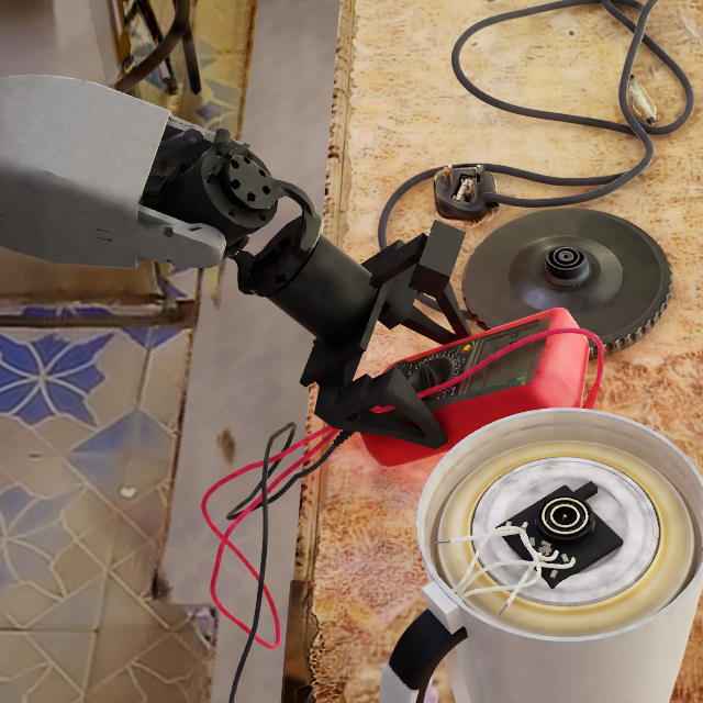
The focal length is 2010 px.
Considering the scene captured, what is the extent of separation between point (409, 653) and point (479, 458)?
13.1cm

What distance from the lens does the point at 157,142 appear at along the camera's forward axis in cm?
130.5

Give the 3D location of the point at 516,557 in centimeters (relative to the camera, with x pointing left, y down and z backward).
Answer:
(-9.1, 11.3, -110.3)

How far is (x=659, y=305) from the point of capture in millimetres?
1483

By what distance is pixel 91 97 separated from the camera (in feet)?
4.297

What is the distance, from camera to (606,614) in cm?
108.0

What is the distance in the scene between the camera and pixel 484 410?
1.338 metres

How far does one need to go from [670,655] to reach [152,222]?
0.430m

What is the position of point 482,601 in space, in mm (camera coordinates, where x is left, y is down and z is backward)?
(-71, 136, -1094)

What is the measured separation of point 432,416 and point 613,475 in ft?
0.754

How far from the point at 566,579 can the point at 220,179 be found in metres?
0.369

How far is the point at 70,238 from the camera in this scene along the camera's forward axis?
1.308 meters

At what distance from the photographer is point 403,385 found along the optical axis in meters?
1.322

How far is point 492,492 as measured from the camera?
3.740 ft

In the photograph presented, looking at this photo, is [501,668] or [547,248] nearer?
[501,668]

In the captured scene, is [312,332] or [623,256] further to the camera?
[623,256]

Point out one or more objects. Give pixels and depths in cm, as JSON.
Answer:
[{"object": "black power cord", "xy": [472, 200], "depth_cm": 157.6}]

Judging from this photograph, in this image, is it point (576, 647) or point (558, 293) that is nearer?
point (576, 647)
